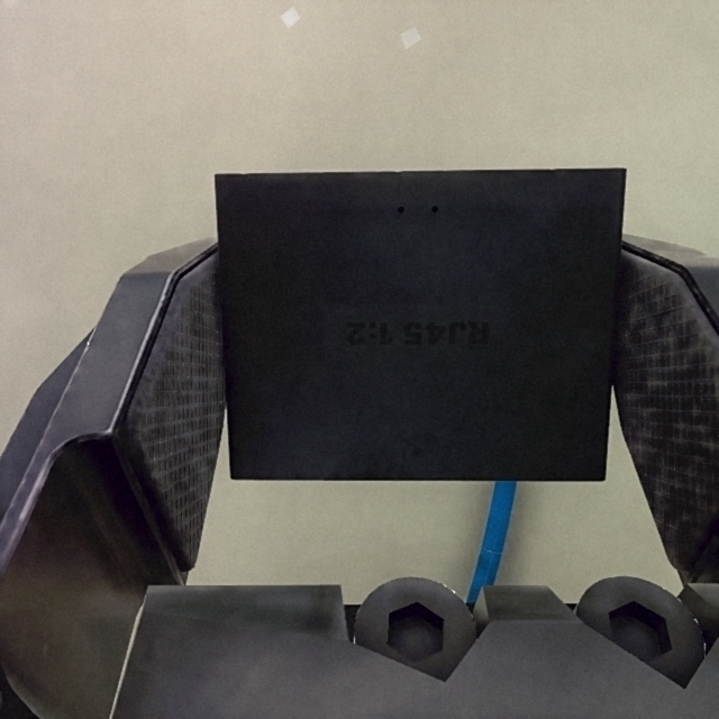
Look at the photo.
Q: please estimate depth for the small black box located at (480, 337)
Report lengths in centimeters.
A: about 8.9 cm
Q: nearer the camera? the surface at (320, 479) or the blue ethernet cable located at (493, 535)
A: the surface at (320, 479)
Q: Does the surface at (53, 167) fall at a range of less than 10 cm from the camera?
A: no
Q: Depth difference? the surface at (44, 292) vs. the surface at (139, 281). Report lengths in centimeters.
A: about 11.9 cm
Q: Does the surface at (32, 284) appear closer to the camera than the surface at (202, 487) in this picture?
A: no
Q: how far between the surface at (202, 487) and the blue ethernet cable located at (493, 535)
Report lengths in centimeters.
A: about 9.1 cm
Q: What's the z-distance of the surface at (551, 135) from the camera in centimeters?
A: about 16.6 cm
